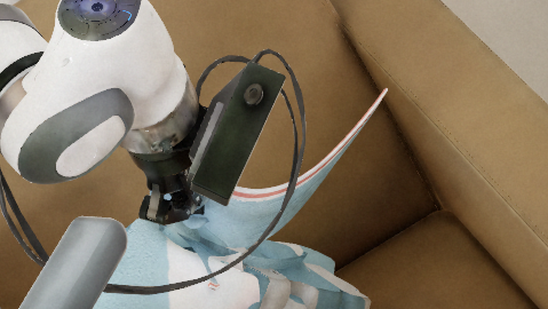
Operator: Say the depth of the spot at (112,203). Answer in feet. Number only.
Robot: 7.6
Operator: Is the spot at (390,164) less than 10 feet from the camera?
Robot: yes
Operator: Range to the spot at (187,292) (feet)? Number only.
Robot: 6.5
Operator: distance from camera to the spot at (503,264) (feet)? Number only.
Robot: 7.6
